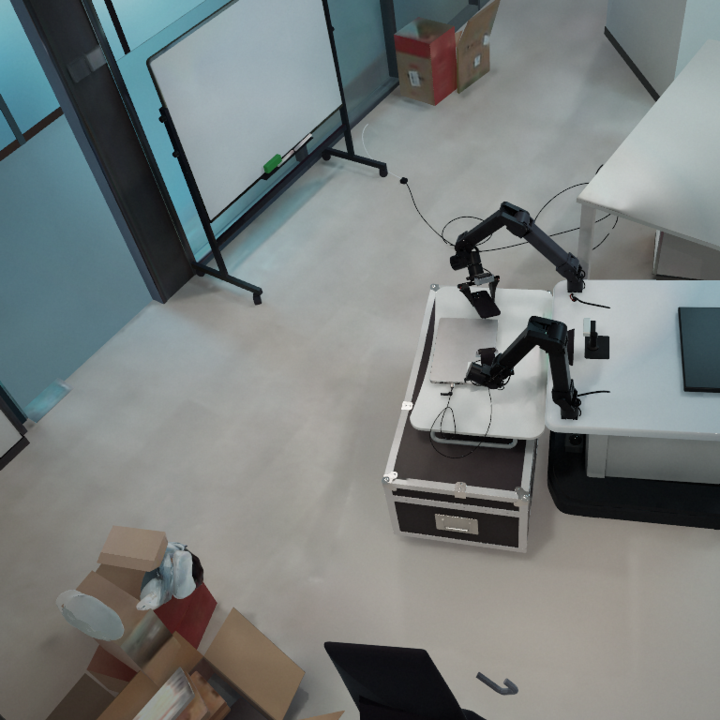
**Does the camera see the black phone near (486, 301) from a shorter distance than the spot at pixel (715, 362)?**
no

**Does the camera see the spot at pixel (672, 491) from a shorter distance than the spot at pixel (593, 427)?**
no

**I want to know how far the spot at pixel (632, 444) is from the camera. Give it in cm. Digits only.**
295

